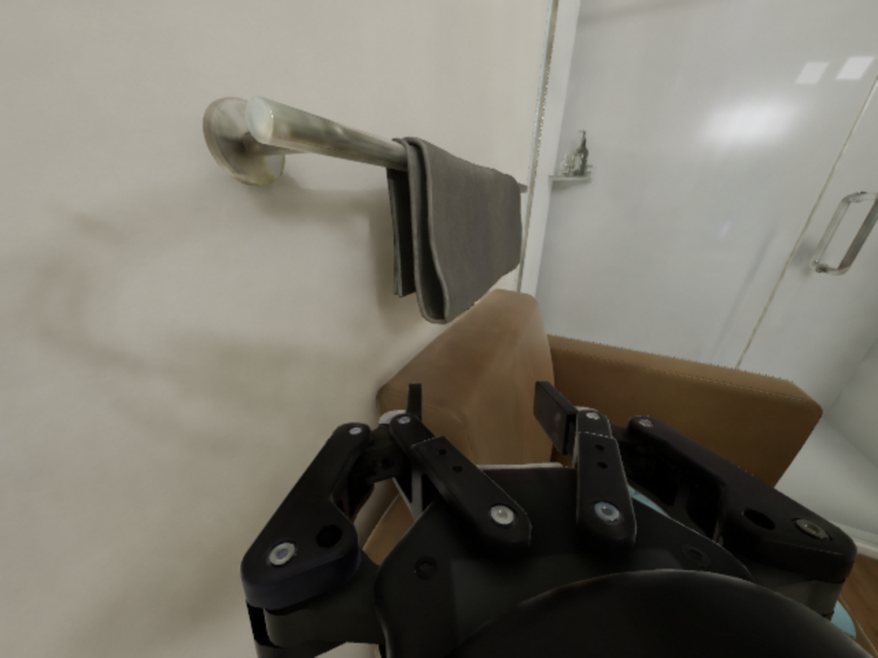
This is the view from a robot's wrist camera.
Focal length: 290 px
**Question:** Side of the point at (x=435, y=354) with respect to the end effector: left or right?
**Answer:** left

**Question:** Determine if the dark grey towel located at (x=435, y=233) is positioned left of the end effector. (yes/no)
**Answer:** Yes

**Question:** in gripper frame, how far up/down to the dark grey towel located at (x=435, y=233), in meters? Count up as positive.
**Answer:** 0.098

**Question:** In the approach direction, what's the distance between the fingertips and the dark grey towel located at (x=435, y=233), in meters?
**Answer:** 0.113

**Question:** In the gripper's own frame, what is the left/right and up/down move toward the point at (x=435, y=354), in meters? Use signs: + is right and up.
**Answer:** (-0.012, -0.072)

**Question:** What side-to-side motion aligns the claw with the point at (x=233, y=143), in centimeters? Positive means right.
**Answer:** -14.7

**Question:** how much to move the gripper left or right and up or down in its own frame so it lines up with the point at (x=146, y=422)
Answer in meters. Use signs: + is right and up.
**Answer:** (-0.196, -0.018)

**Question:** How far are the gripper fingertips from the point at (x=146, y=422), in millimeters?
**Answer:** 197

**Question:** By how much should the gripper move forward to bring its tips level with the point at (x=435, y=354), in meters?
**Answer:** 0.286

